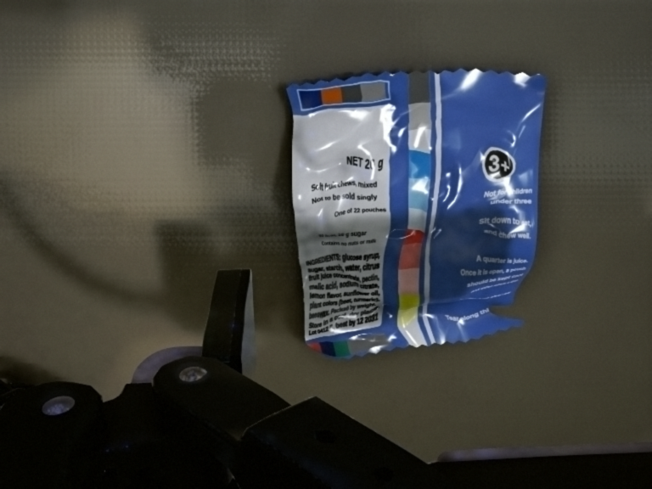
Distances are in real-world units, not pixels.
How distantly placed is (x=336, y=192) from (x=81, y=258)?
7.6 cm

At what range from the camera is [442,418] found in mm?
238

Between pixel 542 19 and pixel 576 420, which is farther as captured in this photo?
pixel 576 420

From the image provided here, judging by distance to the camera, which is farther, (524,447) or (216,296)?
(216,296)

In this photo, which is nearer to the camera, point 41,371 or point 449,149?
point 449,149

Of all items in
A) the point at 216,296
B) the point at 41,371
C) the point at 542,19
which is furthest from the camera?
the point at 41,371

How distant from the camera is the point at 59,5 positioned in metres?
0.19

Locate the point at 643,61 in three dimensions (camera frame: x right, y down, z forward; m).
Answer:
(0.084, -0.048, 0.197)

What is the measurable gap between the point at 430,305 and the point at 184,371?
120 millimetres

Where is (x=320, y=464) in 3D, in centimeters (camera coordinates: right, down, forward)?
(-0.1, 2.5, 8.4)

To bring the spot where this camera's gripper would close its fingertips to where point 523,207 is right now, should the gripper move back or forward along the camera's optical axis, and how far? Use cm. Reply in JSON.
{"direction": "forward", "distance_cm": 2.9}

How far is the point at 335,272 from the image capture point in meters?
0.21

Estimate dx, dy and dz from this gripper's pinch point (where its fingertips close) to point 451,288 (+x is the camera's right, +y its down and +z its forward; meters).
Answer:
(0.008, 0.005, 0.037)

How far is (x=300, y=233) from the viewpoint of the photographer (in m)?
0.20

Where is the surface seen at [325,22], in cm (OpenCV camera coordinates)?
(0.0, -5.7, 19.0)

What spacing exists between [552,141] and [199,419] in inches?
5.55

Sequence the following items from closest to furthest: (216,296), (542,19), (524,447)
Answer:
(524,447) → (216,296) → (542,19)

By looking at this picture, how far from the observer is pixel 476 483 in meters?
0.09

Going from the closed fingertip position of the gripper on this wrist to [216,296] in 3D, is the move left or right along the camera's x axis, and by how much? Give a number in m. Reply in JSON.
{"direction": "left", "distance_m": 0.048}

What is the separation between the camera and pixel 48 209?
0.676ft

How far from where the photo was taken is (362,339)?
215mm

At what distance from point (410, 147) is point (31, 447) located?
0.415 ft

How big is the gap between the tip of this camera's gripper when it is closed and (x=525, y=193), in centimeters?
4.4

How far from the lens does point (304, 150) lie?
0.20 meters

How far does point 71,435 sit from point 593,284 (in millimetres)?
168

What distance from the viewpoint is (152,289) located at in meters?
0.22

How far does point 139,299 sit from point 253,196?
0.05 meters
